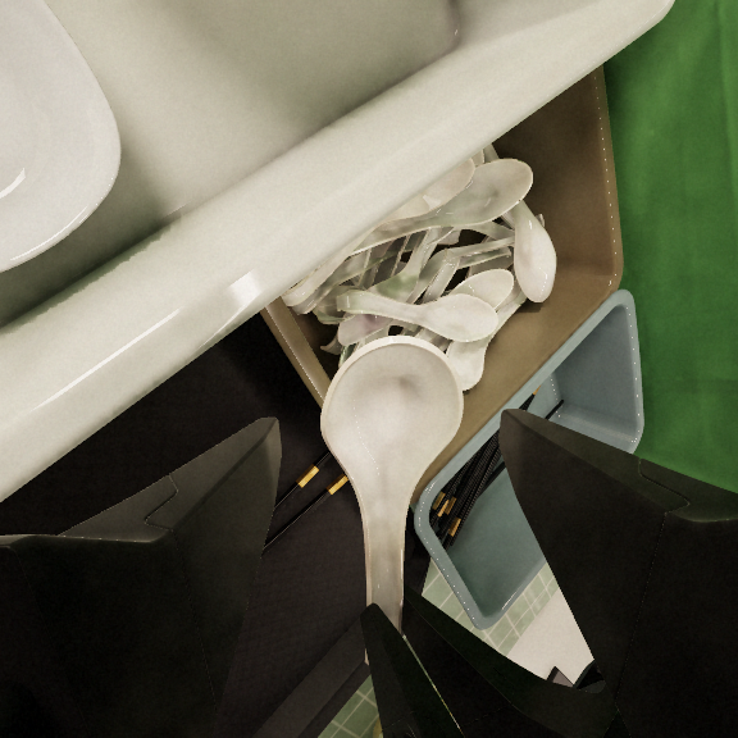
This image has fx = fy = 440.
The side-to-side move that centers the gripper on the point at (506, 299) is one hundred twenty-eight millimetres right.
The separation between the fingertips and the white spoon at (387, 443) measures forty millimetres.
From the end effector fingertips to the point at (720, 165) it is three hundred sixty millimetres.
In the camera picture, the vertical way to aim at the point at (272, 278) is up.
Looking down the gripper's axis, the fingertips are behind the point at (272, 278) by sixty-nine millimetres.
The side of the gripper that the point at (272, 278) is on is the left.
